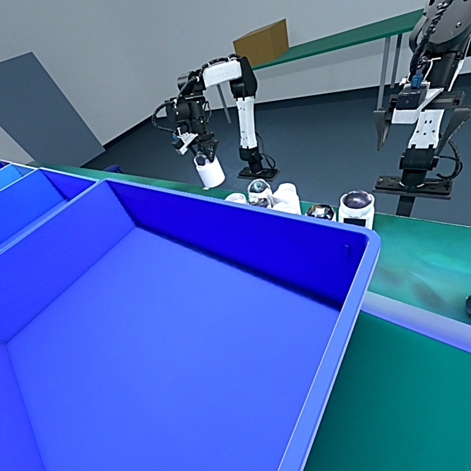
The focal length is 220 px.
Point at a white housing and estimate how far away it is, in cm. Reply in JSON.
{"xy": [216, 177], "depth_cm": 88.8}
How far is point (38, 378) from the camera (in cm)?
38.5
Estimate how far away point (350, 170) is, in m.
2.110
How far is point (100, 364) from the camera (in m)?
0.366
